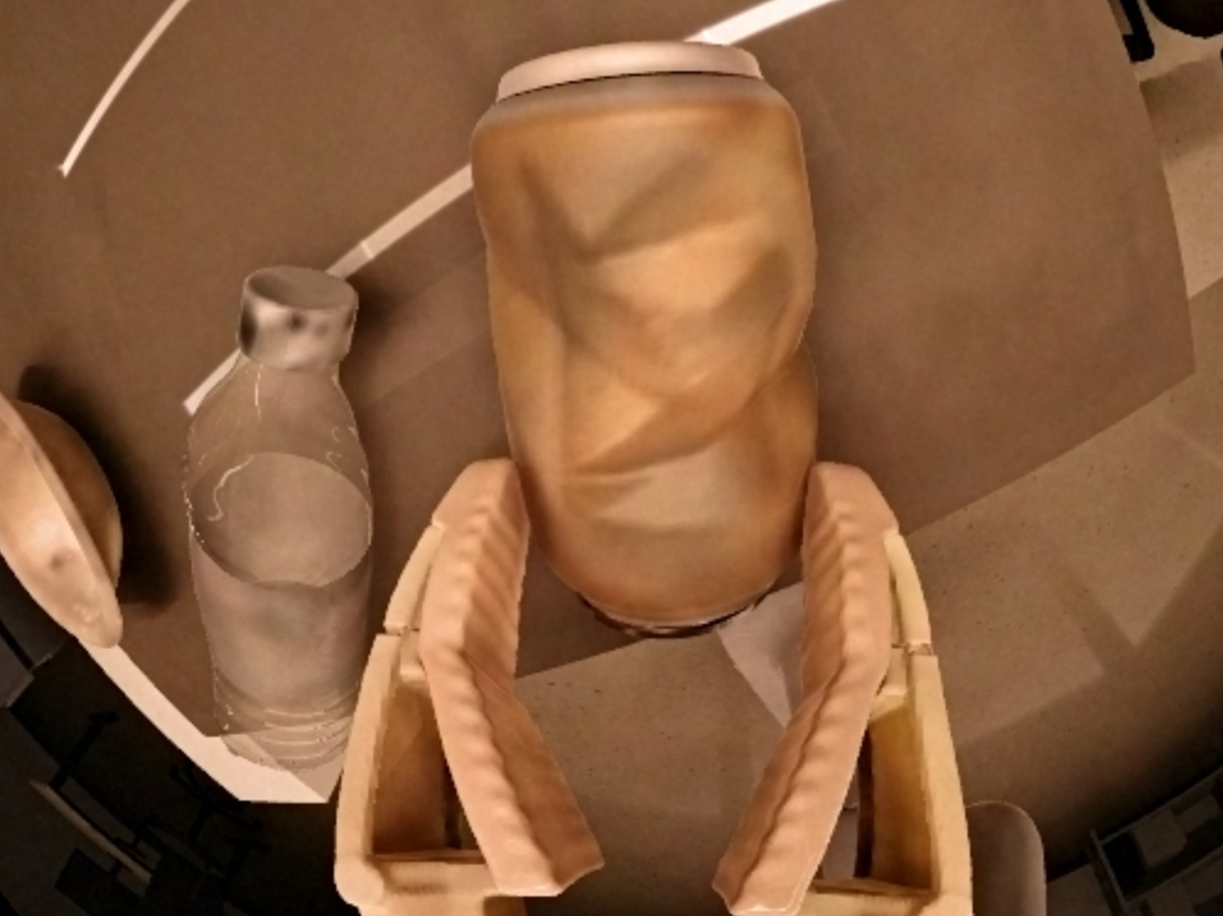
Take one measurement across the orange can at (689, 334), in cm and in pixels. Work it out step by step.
Physical span ≈ 6.2 cm
Endpoints: (496, 361), (807, 319)
Apparent span = √((807 - 496)² + (361 - 319)²) = 314 px
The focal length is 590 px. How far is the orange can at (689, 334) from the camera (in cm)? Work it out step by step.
Depth = focal length × physical span / apparent span = 590 × 6.2 / 314 = 11.6 cm
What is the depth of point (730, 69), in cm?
9.1
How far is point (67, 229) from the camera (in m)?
0.141
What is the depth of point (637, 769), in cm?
158.4
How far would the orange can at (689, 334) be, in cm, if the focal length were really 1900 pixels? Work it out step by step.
Depth = focal length × physical span / apparent span = 1900 × 6.2 / 314 = 37.5 cm
